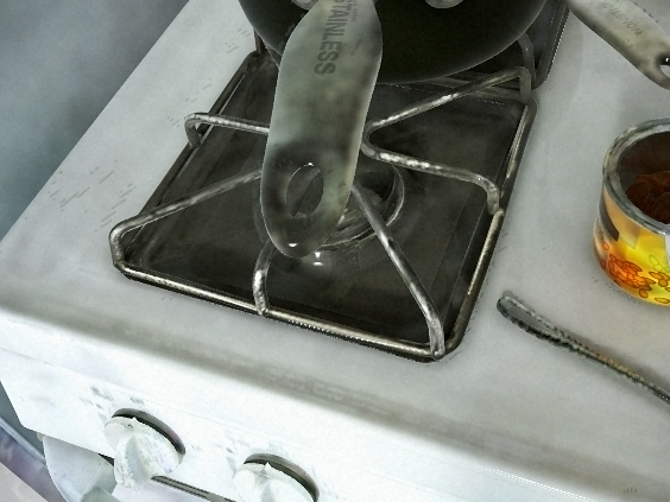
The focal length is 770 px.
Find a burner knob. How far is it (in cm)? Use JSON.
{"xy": [134, 458], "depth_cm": 45.5}
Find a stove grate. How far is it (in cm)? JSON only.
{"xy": [406, 269], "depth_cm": 41.3}
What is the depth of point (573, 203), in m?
0.474
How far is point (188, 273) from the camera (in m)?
0.495
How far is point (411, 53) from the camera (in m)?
0.343
